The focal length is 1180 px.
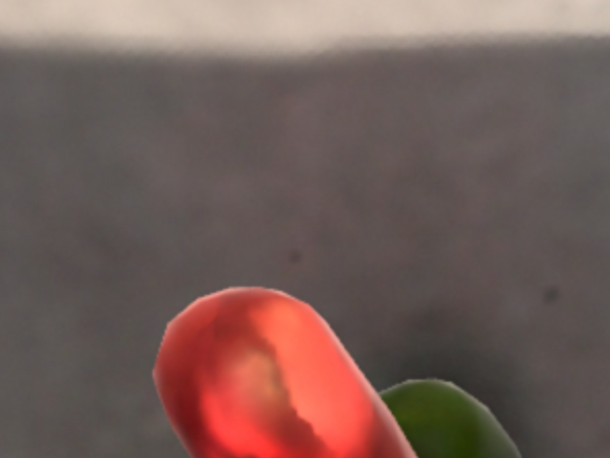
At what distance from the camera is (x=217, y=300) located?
0.097m

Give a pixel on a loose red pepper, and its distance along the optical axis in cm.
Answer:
[264,417], 9.1 cm

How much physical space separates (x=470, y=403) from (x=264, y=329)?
97 millimetres

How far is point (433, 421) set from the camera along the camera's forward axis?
178mm

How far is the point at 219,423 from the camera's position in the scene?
0.091 meters

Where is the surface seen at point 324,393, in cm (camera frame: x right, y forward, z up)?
(0.2, 9.4, -1.3)

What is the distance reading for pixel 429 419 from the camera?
0.583 feet

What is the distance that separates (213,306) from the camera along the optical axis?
0.096 m

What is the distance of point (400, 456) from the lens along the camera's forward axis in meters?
0.103

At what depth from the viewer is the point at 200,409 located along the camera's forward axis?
0.092 m

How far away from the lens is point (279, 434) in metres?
0.092

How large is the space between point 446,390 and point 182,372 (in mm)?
96

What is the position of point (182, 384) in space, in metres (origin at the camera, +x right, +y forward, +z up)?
(-0.010, 0.093, -0.012)
